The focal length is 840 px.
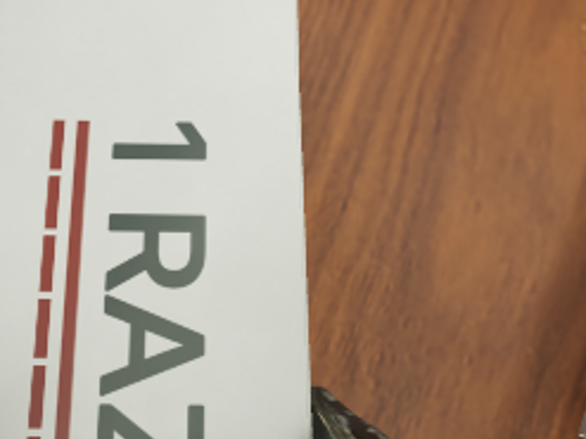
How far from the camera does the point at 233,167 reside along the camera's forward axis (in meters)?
0.141

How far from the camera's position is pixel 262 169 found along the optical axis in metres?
0.141

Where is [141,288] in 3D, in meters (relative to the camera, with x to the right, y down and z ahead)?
(-0.024, 0.011, 0.132)

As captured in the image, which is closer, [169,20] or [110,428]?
[110,428]

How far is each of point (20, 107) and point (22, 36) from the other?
1.4 cm

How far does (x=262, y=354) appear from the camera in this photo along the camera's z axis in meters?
0.131

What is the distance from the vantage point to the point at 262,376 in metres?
0.129

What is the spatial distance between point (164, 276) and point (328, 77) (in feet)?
0.456

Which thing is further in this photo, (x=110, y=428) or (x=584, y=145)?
(x=584, y=145)

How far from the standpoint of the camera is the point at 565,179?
0.259m

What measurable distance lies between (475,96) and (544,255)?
0.052 meters

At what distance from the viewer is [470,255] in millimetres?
248

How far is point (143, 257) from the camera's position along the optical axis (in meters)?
0.133

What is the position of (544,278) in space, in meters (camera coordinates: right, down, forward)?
(0.071, 0.017, 0.249)

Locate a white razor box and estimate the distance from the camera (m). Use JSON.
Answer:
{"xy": [169, 136], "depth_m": 0.141}

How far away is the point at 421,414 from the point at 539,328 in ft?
0.139

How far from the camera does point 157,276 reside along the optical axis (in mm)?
133

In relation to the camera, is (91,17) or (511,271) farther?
(511,271)
